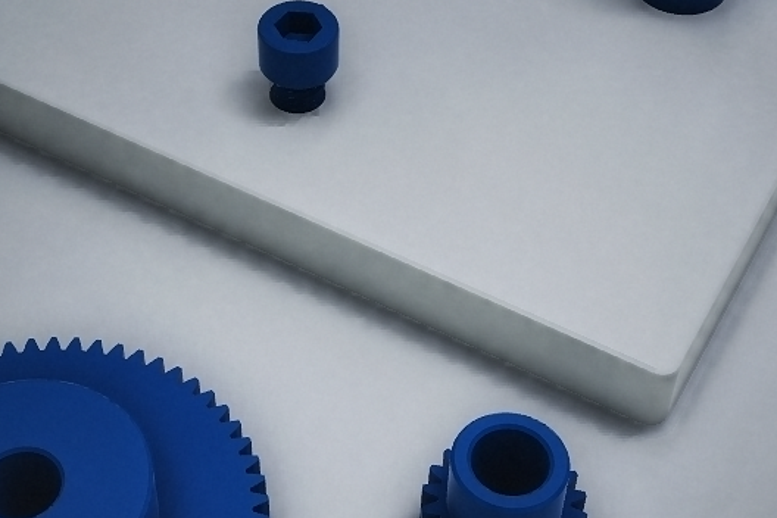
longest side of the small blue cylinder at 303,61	1.8 cm
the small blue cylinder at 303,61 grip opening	1.3 cm
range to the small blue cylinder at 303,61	24.7 cm
